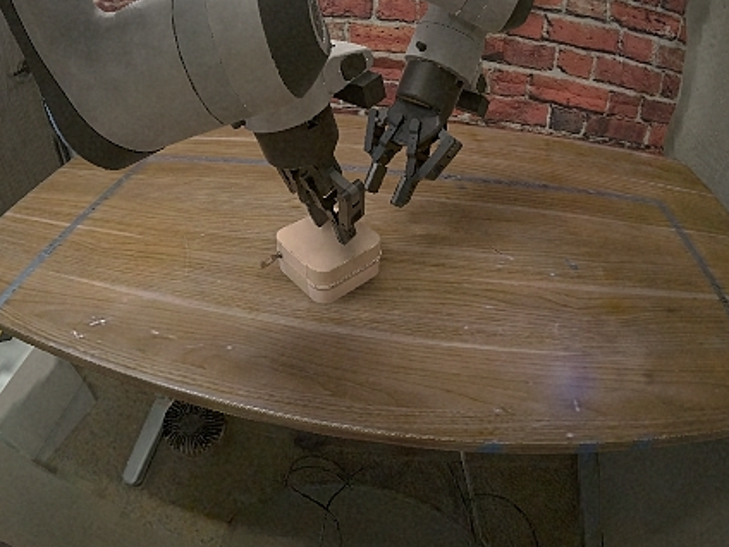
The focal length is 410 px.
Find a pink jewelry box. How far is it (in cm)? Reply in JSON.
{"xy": [315, 274], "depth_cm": 43.5}
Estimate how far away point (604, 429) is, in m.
0.309
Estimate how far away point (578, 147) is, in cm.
82.9
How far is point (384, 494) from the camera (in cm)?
100.1
